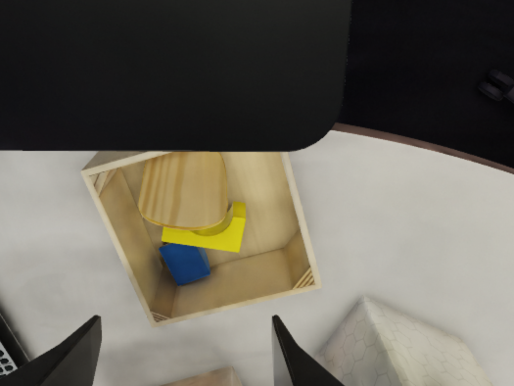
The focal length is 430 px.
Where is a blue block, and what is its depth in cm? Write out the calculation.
Position in the image: (189, 265)
Edges: (168, 266), (205, 252)
Size in pixels = sqrt((205 - 168)^2 + (266 - 252)^2) = 40 px
Physical size: about 3.2 cm
Distance from the camera = focal length * physical size / size in pixels = 430 * 3.2 / 40 = 34.4 cm
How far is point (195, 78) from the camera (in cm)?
16.7
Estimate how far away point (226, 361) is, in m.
0.422
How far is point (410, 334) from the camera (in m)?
0.366
